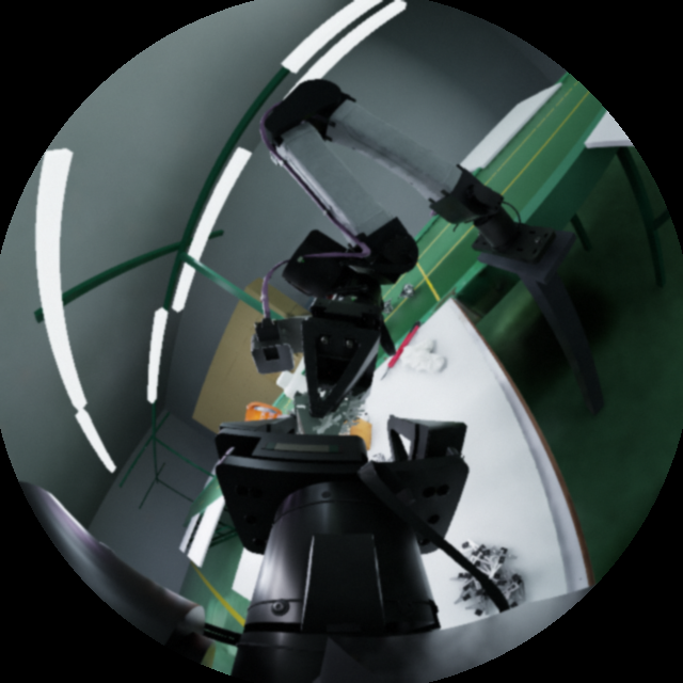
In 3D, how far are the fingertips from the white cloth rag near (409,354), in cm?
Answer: 31.3 cm
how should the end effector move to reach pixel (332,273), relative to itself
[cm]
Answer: left: 1.1 cm / up: 12.8 cm / forward: 11.0 cm
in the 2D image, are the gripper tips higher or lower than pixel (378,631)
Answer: higher
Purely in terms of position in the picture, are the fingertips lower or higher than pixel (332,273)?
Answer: lower
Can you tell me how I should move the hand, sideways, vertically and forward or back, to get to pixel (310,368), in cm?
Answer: left: 2.5 cm / up: 4.2 cm / forward: 1.3 cm
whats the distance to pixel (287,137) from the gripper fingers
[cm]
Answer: 32.9 cm
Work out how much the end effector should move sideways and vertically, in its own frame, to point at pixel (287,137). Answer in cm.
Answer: left: 6.8 cm / up: 31.0 cm
